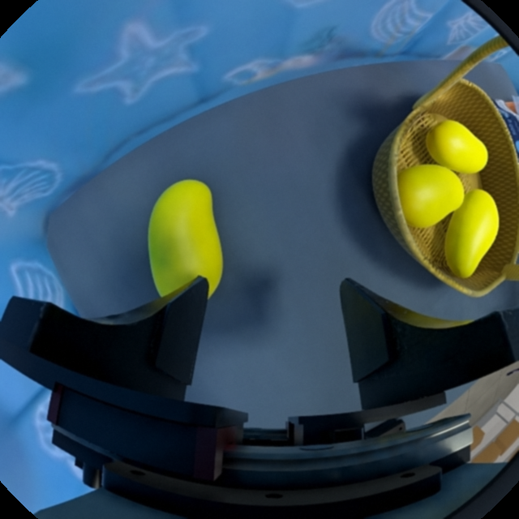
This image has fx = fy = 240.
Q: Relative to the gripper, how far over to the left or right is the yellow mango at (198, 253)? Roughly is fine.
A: left: 6 cm
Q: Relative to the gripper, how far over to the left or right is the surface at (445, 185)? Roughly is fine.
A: right: 17 cm
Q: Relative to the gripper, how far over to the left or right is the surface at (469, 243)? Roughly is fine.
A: right: 22 cm
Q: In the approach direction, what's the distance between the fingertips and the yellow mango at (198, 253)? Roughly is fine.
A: 3 cm
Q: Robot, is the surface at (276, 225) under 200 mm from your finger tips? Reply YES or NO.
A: YES
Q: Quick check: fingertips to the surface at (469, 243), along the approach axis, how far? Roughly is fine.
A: 6 cm
